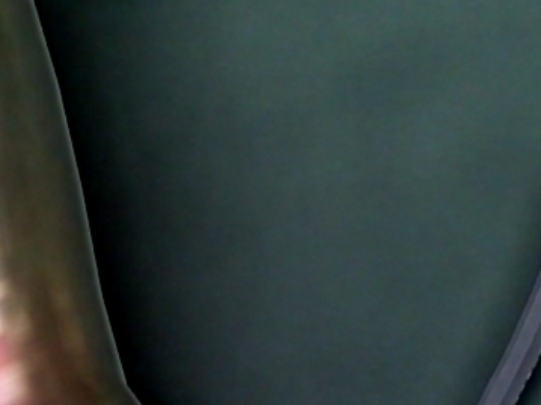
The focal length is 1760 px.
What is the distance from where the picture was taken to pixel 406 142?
25.7cm

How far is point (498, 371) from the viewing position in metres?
0.236

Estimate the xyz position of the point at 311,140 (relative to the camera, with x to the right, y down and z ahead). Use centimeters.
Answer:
(0.6, -0.9, 25.9)

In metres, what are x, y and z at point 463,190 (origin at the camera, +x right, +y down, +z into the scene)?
(0.027, -0.002, 0.253)

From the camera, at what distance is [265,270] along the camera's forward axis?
0.250 metres

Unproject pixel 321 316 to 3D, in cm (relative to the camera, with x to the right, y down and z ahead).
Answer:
(0.7, 1.6, 24.6)

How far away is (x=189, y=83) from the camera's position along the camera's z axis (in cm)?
26.5

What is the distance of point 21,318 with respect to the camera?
21.6 centimetres

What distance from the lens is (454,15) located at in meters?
0.266

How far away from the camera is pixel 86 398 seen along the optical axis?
0.702ft

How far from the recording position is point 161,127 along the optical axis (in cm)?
26.2

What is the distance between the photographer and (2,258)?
218 mm
